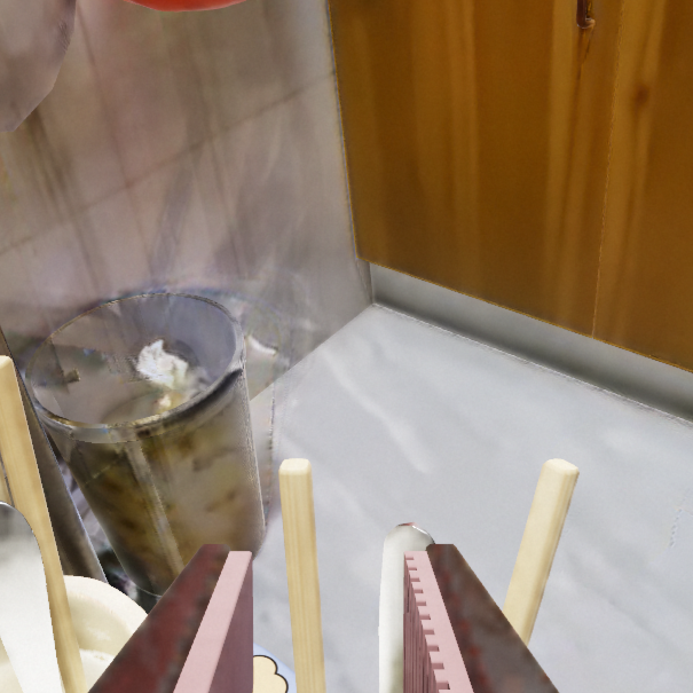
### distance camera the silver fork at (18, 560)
It's about 221 mm away.

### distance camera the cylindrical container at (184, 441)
It's about 918 mm away.

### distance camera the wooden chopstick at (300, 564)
It's about 178 mm away.

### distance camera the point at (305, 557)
It's about 178 mm away.

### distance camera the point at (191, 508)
It's about 981 mm away.

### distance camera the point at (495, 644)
It's about 85 mm away.

